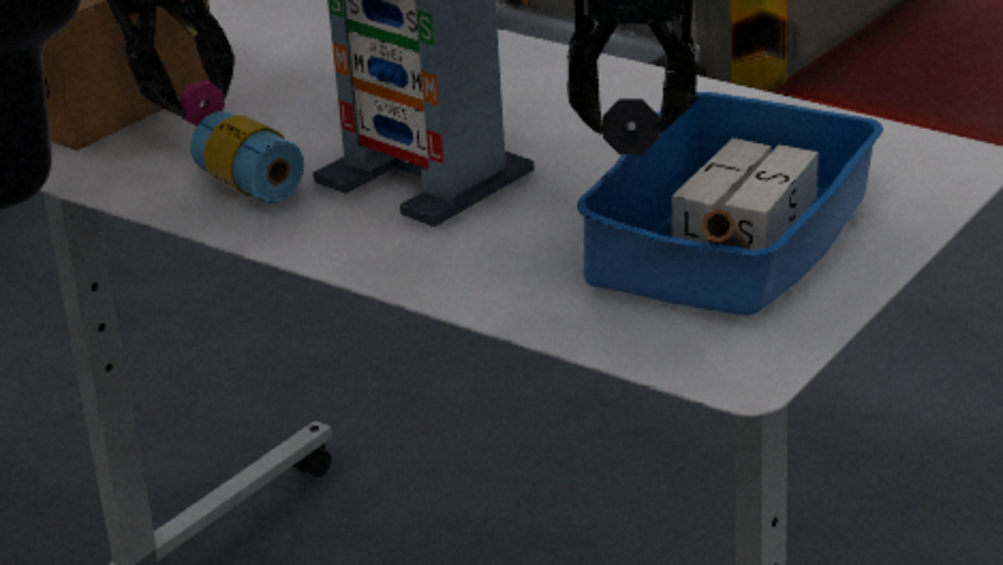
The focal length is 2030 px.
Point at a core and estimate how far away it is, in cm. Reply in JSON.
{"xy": [713, 227], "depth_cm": 188.9}
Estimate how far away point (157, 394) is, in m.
3.288
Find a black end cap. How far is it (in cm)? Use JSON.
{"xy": [625, 138], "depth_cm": 175.6}
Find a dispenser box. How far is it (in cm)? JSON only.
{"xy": [445, 16], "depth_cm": 202.7}
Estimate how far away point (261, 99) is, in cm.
237.6
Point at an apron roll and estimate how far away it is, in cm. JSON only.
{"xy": [283, 172], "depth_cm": 213.7}
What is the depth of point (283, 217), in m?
2.118
